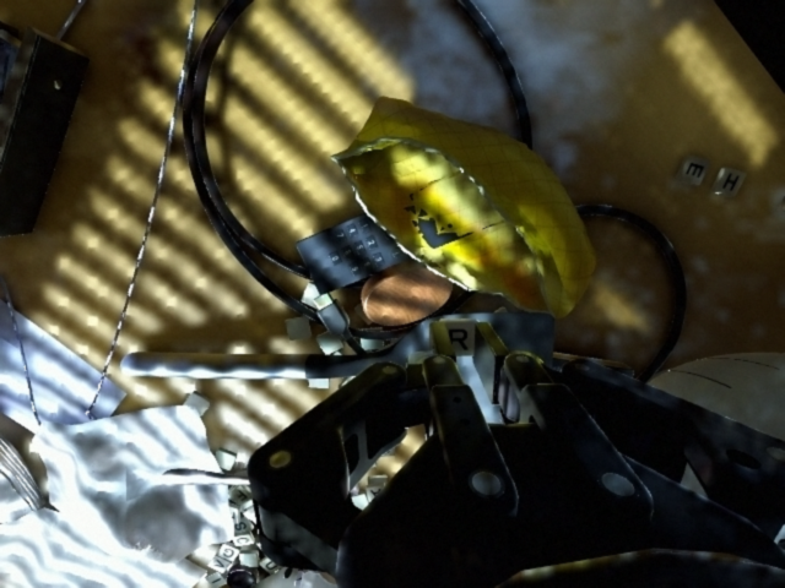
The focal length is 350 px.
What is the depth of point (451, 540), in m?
0.063
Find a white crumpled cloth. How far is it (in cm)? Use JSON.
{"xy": [155, 528], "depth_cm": 32.6}
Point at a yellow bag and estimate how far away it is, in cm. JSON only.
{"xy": [532, 228], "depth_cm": 23.8}
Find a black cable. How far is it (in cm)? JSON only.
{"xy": [201, 177], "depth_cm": 25.7}
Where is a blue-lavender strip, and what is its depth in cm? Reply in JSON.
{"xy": [60, 365], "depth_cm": 30.0}
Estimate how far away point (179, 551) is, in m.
0.335
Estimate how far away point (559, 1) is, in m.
0.235
